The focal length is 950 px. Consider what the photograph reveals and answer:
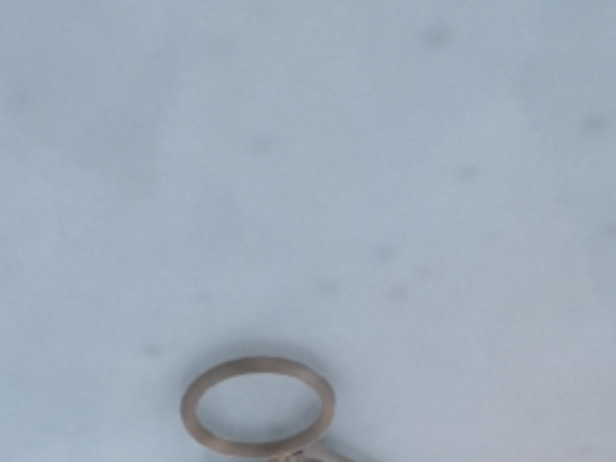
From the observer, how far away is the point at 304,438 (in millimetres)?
125

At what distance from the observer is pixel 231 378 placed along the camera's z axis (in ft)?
0.38

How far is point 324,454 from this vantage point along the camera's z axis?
0.419 ft

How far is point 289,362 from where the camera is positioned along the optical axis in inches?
4.53

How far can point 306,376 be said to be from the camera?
11.6 centimetres
